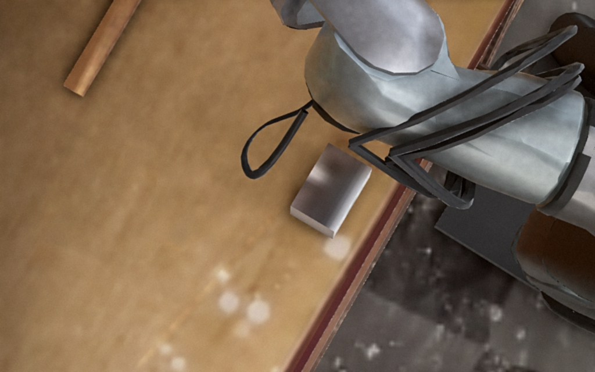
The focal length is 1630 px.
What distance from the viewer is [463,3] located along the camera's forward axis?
3.851ft

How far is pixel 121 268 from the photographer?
1158 mm

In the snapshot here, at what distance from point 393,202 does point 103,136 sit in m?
0.21

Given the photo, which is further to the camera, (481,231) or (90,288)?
(481,231)

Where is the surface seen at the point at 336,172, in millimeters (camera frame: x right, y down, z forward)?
(27, -9, 1126)

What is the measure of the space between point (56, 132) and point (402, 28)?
1.263 ft

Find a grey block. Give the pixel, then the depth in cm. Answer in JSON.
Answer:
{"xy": [334, 187], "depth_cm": 112.5}

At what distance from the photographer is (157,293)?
1.16m

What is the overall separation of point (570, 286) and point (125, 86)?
43.9cm

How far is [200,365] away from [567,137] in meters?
0.39

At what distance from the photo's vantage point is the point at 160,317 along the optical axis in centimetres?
115.3

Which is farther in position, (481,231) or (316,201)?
(481,231)

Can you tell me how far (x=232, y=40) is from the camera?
1.18 meters

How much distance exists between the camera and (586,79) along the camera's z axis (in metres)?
1.94

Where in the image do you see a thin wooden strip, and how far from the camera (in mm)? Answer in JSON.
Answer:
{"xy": [107, 36], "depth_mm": 1168}

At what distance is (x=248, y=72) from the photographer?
117.2 cm

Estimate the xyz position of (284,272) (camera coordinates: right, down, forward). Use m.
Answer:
(-0.009, 0.061, 1.154)

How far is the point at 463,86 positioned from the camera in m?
0.87
